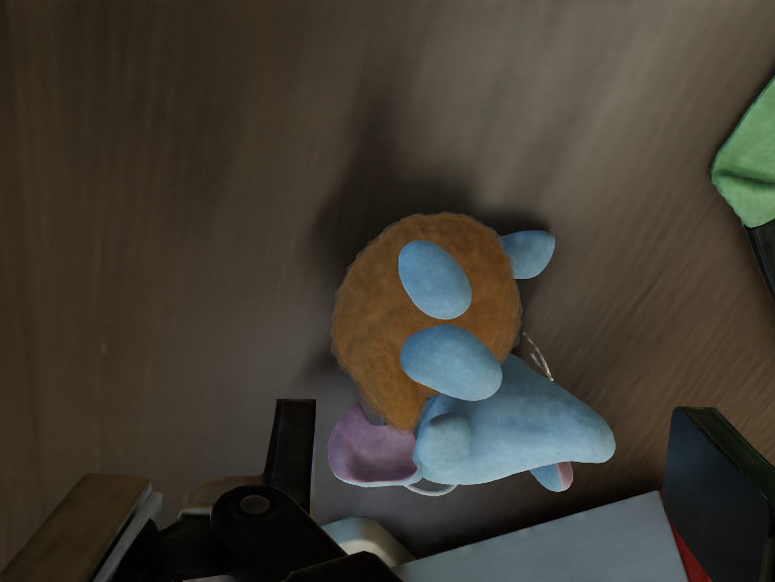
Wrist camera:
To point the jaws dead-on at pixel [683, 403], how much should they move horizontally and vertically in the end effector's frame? 70 mm to the right, 24 mm down
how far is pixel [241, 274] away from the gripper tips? 76 mm
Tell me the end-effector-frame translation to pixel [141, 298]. 78 mm to the left, 11 mm up, 55 mm forward
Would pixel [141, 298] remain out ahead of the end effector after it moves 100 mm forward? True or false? false
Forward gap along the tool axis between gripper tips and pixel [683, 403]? 74 mm
